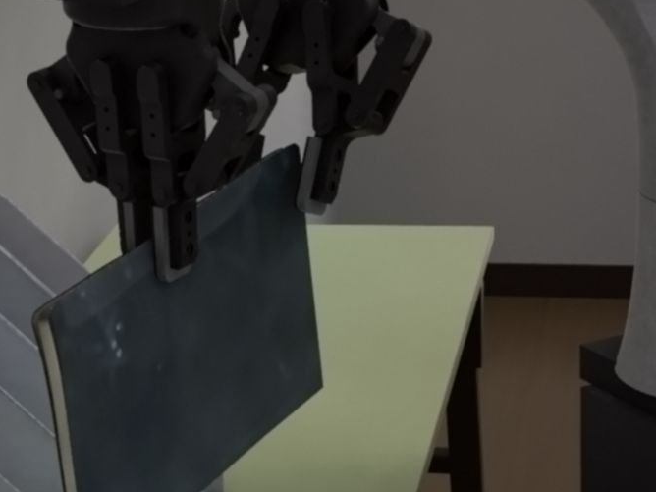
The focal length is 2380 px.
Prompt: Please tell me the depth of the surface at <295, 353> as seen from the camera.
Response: Roughly 4 feet from the viewpoint.

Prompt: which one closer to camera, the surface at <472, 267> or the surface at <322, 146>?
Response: Going with the surface at <322, 146>.

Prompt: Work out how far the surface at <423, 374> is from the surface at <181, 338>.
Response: I'd say 3 feet.

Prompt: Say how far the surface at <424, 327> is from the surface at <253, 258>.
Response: 3 feet

